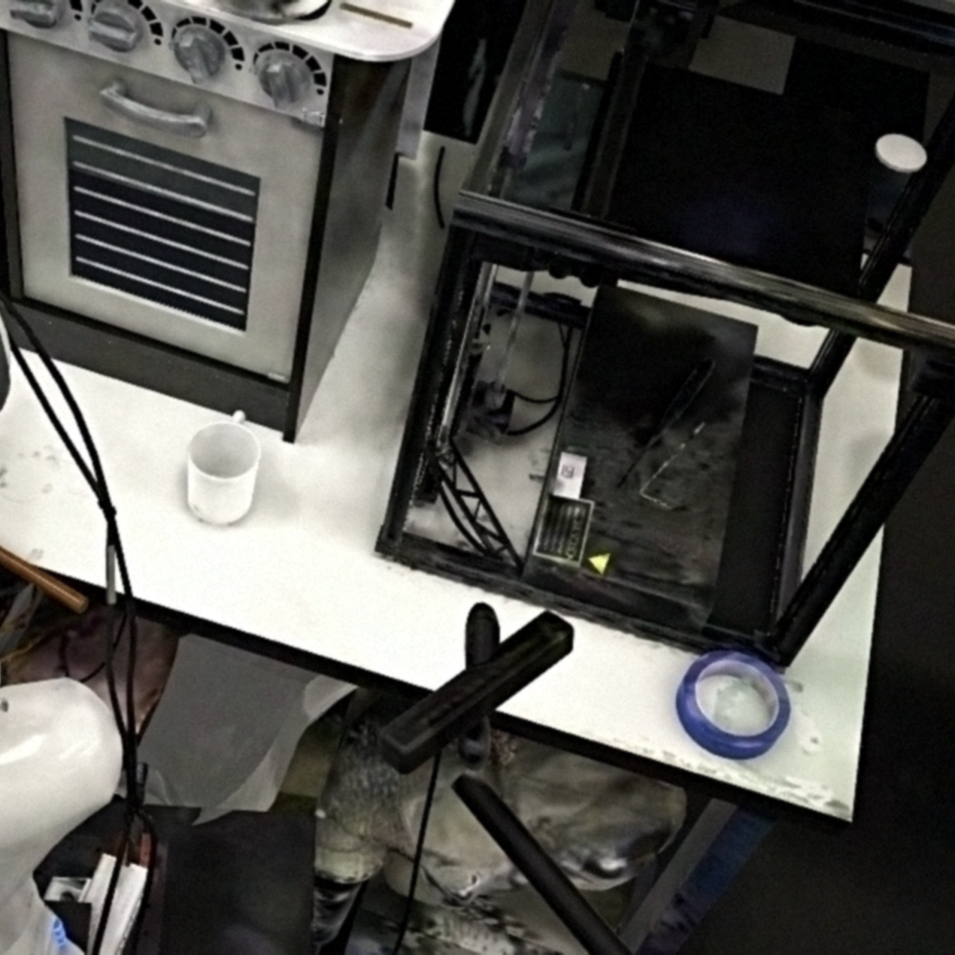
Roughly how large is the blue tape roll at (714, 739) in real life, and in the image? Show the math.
Physical span ≈ 10.1 cm
Edges: (686, 674), (780, 736)
Apparent span = sqrt((780 - 686)^2 + (736 - 674)^2) = 113 px
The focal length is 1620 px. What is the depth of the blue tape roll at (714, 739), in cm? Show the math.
Distance from the camera = focal length * physical span / apparent span = 1620 * 10.1 / 113 = 144.8 cm
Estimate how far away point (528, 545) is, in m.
1.59
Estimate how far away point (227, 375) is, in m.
1.63
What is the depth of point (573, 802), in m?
1.73
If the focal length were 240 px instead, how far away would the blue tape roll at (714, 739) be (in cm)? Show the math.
Distance from the camera = focal length * physical span / apparent span = 240 * 10.1 / 113 = 21.5 cm
